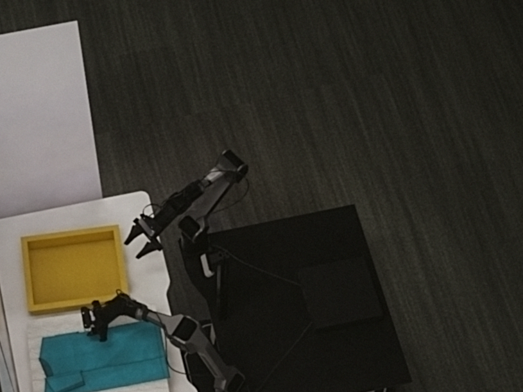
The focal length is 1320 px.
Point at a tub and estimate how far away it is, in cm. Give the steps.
Position in the image: (90, 258)
Edges: (24, 276), (124, 263)
Apparent size = √((124 − 24)² + (276 − 263)²) = 101 px
True size ≈ 35.6 cm
Depth = focal length × true size ÷ apparent size = 1320 × 35.6 ÷ 101 = 465.3 cm
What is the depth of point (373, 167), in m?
5.826
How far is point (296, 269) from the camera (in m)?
4.744
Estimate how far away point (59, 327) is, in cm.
454.6
